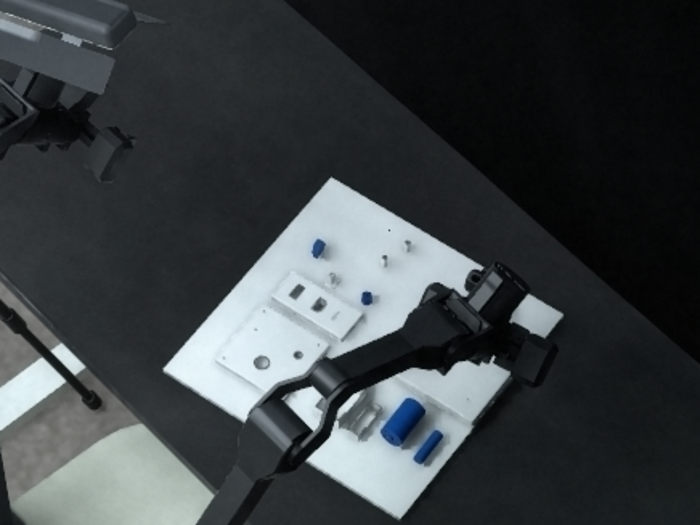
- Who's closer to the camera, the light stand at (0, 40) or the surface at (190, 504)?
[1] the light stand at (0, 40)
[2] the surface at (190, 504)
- 1
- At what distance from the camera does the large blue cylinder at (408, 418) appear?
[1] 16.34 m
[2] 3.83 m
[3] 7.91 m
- 2
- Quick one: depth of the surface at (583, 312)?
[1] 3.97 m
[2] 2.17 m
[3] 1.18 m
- 1
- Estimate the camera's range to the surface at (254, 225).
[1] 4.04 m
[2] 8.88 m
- 1
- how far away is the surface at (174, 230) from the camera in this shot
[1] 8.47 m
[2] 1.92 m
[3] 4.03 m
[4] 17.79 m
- 3
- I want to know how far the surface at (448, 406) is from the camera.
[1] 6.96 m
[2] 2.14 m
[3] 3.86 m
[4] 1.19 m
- 3
